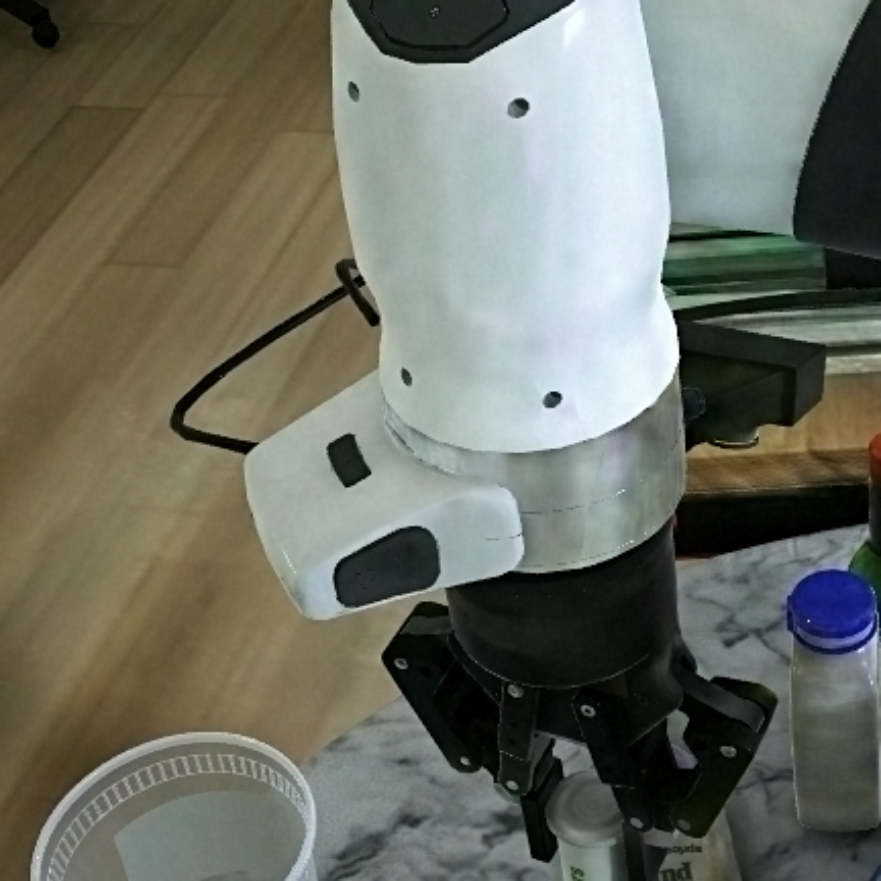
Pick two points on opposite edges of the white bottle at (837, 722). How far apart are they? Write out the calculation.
Physical size ~ 4.1 cm
Endpoints: (791, 724), (880, 722)
Apparent size = sqrt((880 - 791)**2 + (724 - 722)**2) = 89 px
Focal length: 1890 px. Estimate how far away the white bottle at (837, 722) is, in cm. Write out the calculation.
Distance from the camera = focal length * physical size / apparent size = 1890 * 4.1 / 89 = 87.1 cm
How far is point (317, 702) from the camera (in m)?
2.041
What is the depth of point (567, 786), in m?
0.685
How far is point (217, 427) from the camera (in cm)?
242.8
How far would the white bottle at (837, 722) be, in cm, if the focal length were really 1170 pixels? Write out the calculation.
Distance from the camera = focal length * physical size / apparent size = 1170 * 4.1 / 89 = 53.9 cm
